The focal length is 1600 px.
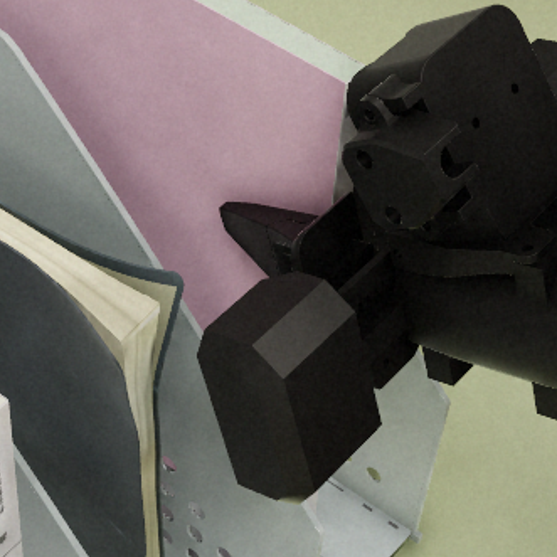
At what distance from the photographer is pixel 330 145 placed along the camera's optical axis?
0.51 meters

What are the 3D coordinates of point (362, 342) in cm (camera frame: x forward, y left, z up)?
(47.7, -2.5, -1.9)

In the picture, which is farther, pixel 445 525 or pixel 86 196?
pixel 445 525

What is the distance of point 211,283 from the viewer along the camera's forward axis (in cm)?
59.4

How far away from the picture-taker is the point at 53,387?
1.780 ft

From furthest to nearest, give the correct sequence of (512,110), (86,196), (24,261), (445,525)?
(445,525)
(86,196)
(24,261)
(512,110)

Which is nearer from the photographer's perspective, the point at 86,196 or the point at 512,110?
the point at 512,110

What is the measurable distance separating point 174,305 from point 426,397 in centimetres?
16.2

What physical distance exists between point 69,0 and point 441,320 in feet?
0.58

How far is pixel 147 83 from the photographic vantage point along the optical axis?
54.9 centimetres

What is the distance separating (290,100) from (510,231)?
0.296ft

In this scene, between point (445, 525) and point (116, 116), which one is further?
point (445, 525)

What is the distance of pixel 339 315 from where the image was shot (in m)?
0.46

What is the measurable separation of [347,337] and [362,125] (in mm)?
62

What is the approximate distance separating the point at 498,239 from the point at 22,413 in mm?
204

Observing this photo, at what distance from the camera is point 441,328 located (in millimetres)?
482

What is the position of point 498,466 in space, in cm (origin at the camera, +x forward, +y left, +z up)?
(72.7, -10.1, -8.6)

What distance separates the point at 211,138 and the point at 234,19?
0.05 meters

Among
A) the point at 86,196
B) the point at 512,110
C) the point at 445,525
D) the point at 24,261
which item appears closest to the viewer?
the point at 512,110

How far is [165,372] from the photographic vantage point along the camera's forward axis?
589 mm

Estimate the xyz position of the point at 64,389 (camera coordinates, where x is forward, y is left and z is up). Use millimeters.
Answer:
(536, 72, -37)

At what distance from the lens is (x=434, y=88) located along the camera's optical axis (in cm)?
44.1

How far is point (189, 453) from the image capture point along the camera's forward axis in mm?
609
